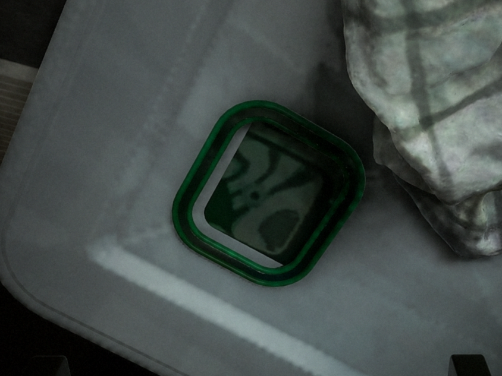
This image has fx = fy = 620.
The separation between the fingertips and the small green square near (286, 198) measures 6 inches.
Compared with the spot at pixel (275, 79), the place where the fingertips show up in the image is lower.
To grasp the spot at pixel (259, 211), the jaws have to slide left.
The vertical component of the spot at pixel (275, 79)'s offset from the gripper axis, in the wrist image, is 1 inch up.
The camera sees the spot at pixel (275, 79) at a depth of 11 inches.
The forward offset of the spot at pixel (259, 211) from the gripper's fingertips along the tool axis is 6 inches.
